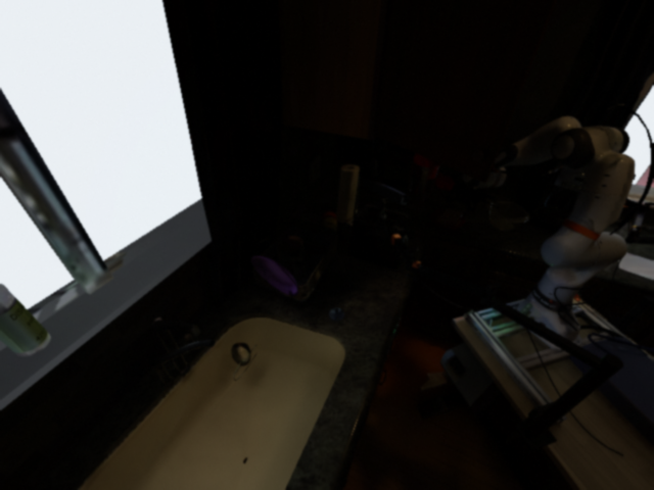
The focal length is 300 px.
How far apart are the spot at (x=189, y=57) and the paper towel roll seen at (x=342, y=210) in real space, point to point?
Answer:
0.93 m
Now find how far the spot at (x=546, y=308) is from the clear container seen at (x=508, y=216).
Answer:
0.64 m
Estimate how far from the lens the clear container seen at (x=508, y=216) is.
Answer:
1.58 m
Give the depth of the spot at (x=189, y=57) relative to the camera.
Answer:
0.67 m
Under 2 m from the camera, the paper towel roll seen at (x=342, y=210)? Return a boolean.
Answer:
True
